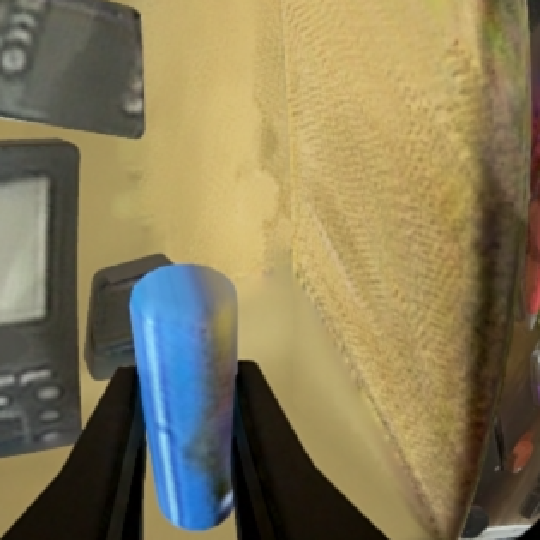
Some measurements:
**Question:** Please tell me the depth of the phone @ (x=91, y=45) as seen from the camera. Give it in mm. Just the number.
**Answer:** 110

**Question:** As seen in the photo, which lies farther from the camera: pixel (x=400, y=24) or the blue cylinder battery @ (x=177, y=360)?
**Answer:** pixel (x=400, y=24)

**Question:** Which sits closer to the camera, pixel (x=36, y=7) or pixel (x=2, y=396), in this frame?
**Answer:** pixel (x=36, y=7)

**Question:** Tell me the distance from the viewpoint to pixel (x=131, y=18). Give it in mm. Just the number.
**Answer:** 112

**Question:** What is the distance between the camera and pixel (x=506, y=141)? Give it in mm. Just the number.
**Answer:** 100

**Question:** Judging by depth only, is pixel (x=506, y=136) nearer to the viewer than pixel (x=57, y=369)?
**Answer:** Yep.

